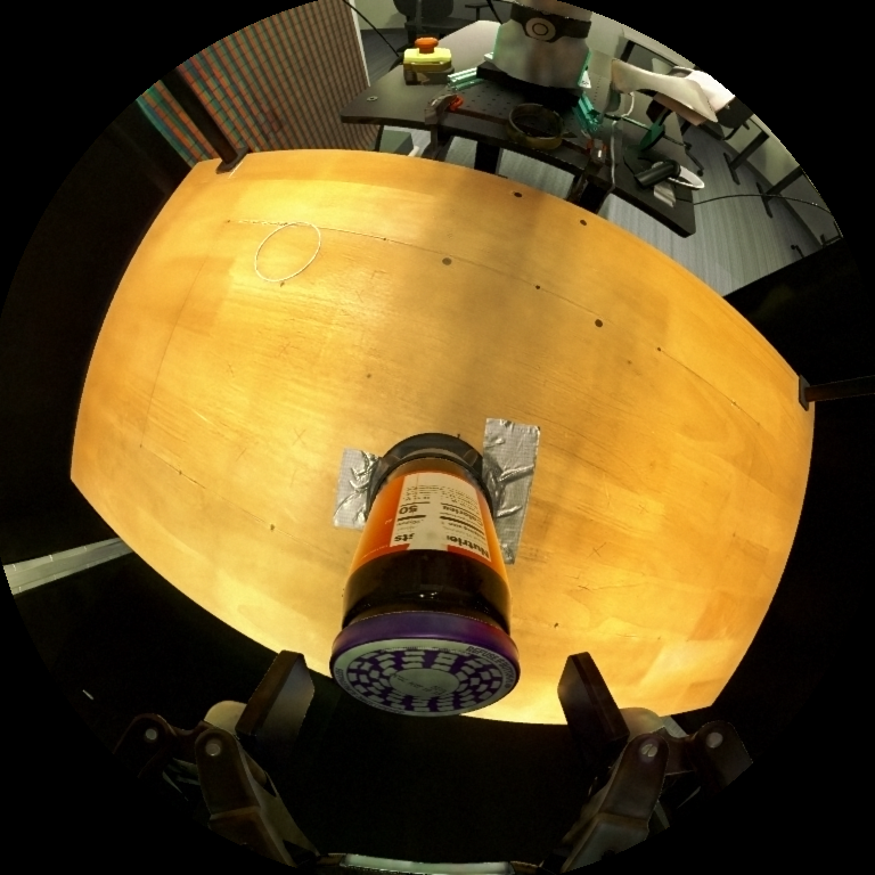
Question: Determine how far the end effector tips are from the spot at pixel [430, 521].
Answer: 2.1 inches

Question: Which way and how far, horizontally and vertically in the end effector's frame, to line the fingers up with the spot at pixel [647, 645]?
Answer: right: 9.9 inches; down: 7.5 inches

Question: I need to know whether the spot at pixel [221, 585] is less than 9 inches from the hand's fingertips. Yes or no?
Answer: no

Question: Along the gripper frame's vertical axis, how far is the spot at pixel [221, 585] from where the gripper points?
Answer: down: 4.2 inches

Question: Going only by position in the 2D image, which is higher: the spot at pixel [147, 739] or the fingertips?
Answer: the fingertips

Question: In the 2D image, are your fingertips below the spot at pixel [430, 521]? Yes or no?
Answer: yes

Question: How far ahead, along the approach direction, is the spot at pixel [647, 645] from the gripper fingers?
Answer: 5.5 inches

